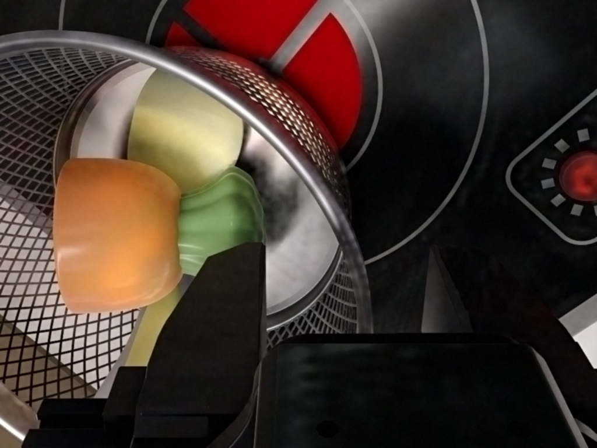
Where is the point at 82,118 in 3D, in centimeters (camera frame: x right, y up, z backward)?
(-5.7, 2.8, -17.8)

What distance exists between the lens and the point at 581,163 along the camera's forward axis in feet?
0.496

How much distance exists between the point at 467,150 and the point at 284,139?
6.4 cm

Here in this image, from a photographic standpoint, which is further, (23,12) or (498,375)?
(23,12)

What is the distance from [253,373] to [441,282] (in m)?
0.044

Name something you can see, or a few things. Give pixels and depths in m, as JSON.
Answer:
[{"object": "toy vegetable", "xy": [97, 208], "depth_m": 0.144}, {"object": "silver mesh basket", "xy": [321, 228], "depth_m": 0.175}]

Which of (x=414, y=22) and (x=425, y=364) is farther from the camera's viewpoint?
(x=414, y=22)

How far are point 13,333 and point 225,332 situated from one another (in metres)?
0.092

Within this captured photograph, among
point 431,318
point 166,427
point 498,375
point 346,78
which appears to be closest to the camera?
point 498,375

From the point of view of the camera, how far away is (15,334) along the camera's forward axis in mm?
172

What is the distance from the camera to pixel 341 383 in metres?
0.060

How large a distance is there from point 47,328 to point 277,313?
3.42 inches

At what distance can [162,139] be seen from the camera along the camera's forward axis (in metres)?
0.171

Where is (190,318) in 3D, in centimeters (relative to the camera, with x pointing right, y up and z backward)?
(-1.7, -1.5, -10.7)

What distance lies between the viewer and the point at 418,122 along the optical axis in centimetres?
15.8

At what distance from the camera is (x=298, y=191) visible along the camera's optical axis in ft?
0.564

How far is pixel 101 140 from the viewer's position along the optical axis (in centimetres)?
17.9

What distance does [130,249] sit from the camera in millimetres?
146
